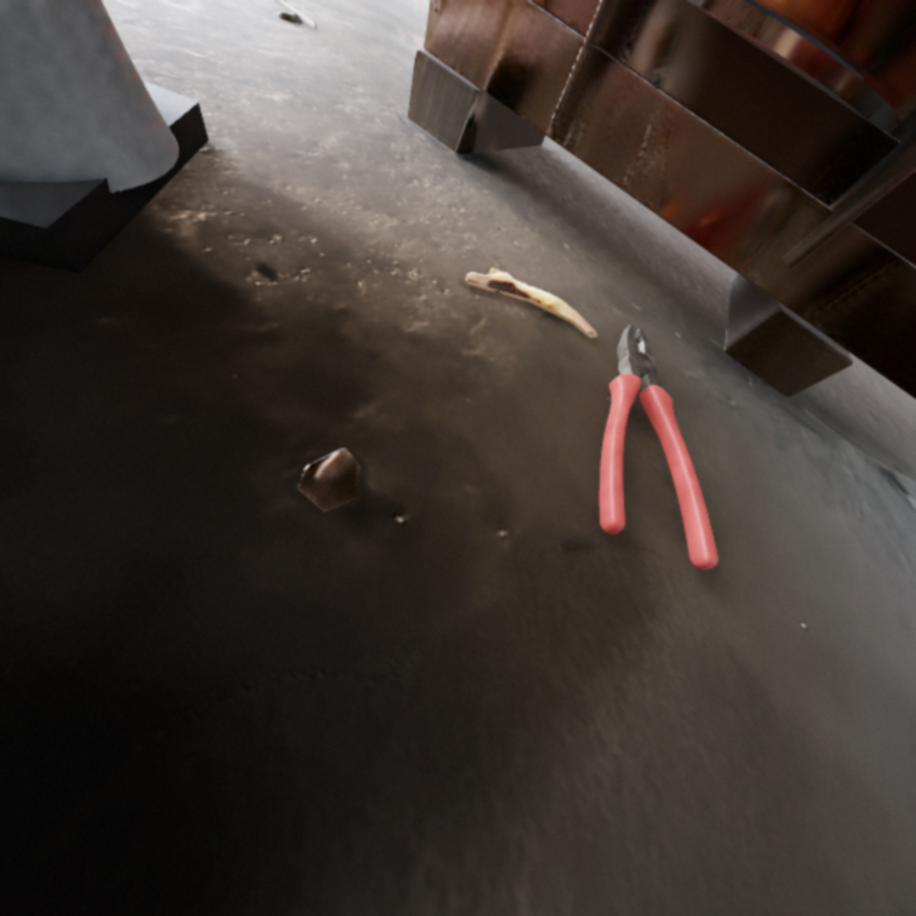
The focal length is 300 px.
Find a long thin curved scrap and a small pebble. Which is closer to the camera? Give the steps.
Long thin curved scrap: pixel (508, 288), depth: about 25.1 cm
Small pebble: pixel (338, 478), depth: about 13.4 cm
Compare the depths: 13.4 < 25.1
Closer to the camera: small pebble
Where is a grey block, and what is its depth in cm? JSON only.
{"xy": [473, 112], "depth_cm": 34.9}
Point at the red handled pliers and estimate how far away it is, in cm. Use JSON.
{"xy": [637, 362], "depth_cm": 24.8}
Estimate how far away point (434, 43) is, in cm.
33.6
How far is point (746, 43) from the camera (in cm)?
24.7
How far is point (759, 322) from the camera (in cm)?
32.7
